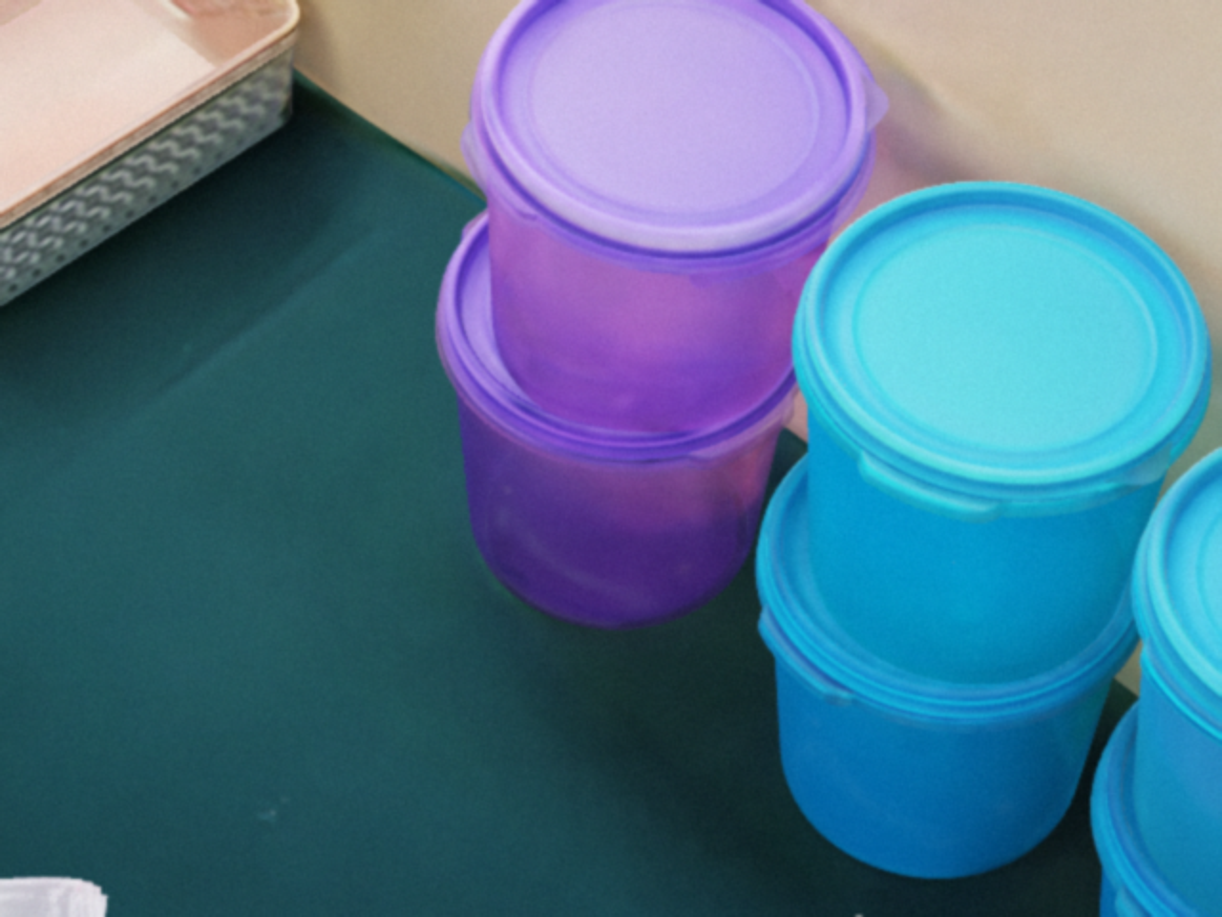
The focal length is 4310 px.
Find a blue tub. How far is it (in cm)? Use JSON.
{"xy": [967, 629], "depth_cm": 222.4}
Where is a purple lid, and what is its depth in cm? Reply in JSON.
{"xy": [646, 178], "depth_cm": 224.5}
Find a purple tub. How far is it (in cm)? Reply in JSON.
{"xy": [602, 369], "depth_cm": 231.7}
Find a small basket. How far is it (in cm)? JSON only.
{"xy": [121, 195], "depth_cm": 269.5}
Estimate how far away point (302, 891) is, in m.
2.395
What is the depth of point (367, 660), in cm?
250.2
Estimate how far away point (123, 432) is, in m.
2.611
